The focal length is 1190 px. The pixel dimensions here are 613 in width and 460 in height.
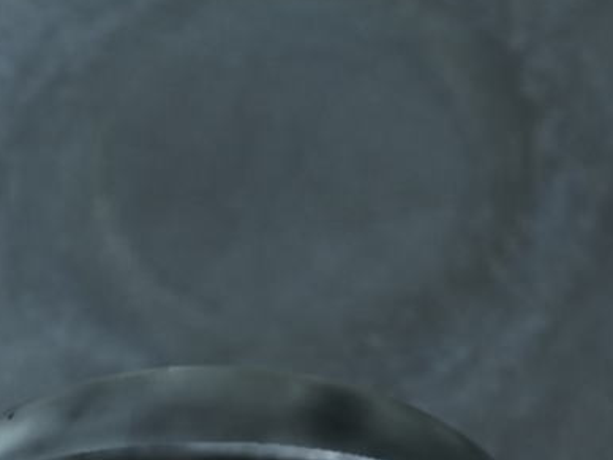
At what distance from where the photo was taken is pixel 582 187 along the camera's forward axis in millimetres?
188

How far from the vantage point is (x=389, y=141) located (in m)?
0.188

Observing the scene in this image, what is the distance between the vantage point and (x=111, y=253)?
0.659 ft

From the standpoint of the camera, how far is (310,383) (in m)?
0.106

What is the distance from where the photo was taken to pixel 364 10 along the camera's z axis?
0.569 ft
